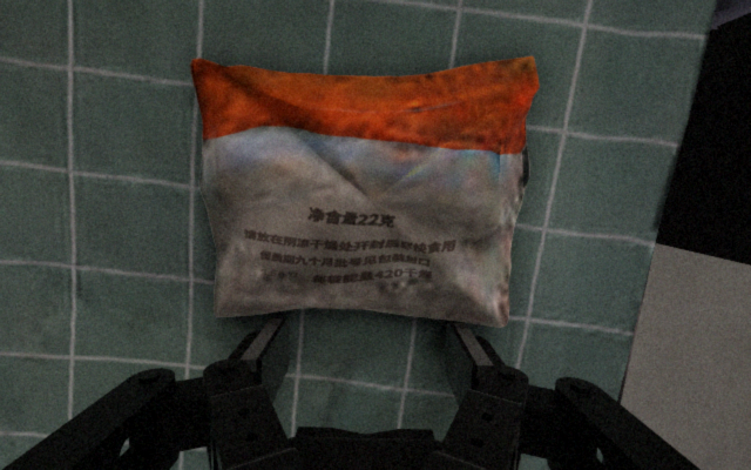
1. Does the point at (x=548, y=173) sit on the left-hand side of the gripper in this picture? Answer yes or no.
No.
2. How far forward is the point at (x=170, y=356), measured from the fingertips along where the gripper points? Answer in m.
0.005 m.
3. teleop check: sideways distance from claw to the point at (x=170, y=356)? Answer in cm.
8.3 cm to the left.
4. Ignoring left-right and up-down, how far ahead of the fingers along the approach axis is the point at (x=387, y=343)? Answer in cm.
0.6 cm.
